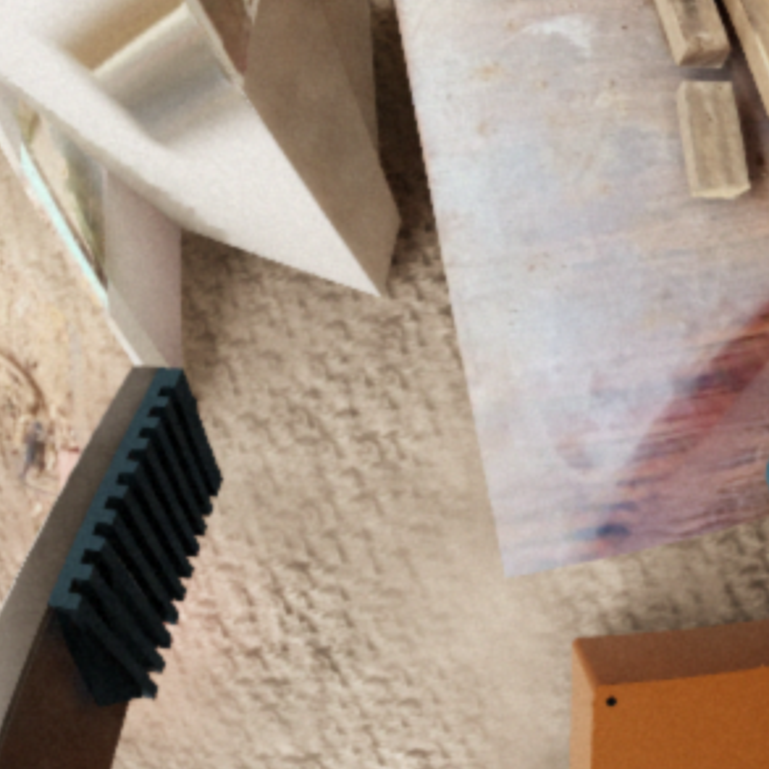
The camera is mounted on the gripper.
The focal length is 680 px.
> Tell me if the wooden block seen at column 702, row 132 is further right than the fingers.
Yes
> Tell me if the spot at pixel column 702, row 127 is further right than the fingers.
Yes
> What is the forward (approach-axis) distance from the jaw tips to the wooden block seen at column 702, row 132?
6.7 inches forward.
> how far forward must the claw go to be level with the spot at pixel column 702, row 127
6.7 inches forward.
